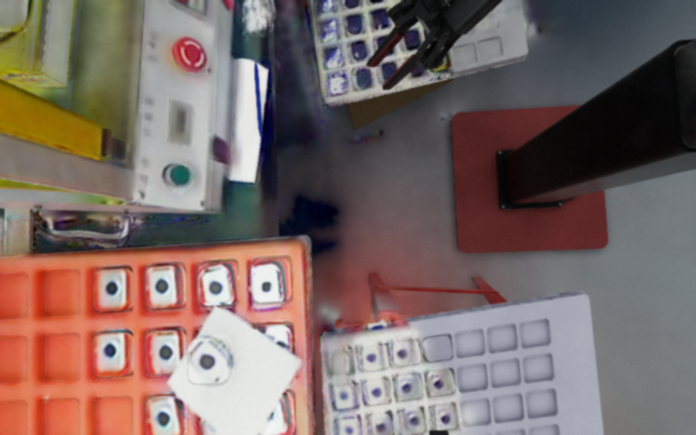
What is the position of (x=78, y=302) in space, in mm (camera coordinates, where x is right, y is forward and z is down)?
(-357, 515, 112)

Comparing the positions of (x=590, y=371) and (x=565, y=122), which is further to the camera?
(x=565, y=122)

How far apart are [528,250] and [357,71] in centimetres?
80.0

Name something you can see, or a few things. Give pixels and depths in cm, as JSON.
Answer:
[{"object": "grey tray", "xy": [527, 386], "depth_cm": 70.5}, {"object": "white paper", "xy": [272, 367], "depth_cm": 48.6}]

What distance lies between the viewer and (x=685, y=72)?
526 mm

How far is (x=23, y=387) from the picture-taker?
1.640 feet

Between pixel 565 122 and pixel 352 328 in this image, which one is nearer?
pixel 352 328

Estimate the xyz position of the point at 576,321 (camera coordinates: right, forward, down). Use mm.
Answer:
(416, 707, 188)

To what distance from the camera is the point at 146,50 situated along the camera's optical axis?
1.393 feet

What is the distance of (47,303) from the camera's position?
51.7cm

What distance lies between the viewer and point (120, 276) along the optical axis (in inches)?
19.84

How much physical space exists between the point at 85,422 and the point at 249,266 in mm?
285

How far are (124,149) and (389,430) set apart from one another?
64.0cm

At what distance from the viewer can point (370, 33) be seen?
895 millimetres

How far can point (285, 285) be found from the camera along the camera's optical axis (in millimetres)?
496

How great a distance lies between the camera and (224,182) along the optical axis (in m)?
0.531

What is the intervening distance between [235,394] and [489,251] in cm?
98.9

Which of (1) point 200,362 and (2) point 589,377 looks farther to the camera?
(2) point 589,377
